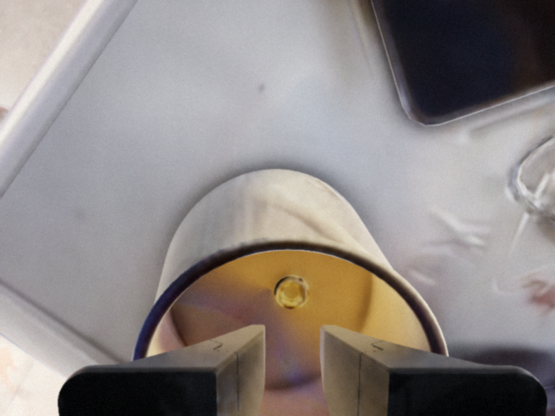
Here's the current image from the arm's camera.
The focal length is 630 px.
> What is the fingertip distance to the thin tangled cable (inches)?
4.5
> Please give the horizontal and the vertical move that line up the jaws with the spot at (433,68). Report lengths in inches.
right by 1.9, then up by 3.0
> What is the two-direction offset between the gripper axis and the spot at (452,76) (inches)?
right by 2.1, then up by 2.9
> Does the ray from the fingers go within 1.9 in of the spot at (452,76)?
no
